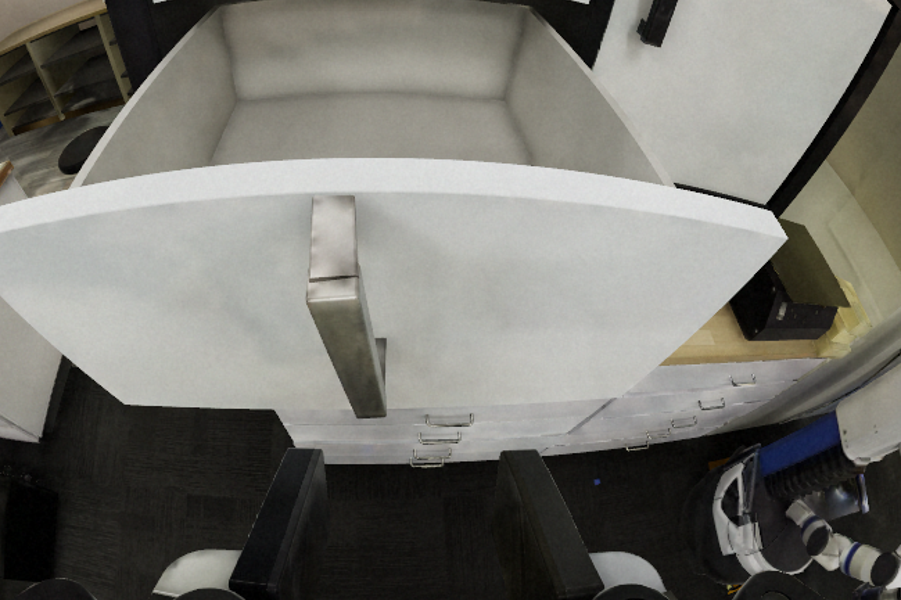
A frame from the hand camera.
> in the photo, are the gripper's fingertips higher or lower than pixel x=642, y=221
lower
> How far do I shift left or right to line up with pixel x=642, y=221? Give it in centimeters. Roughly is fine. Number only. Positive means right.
7
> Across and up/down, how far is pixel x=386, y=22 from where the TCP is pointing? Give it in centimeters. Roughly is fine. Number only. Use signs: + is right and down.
(-1, -25)
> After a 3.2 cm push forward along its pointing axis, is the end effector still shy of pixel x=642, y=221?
yes
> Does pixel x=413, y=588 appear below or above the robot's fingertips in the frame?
below
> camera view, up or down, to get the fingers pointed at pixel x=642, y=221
up
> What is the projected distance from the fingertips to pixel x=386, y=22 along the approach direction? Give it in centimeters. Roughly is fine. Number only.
33
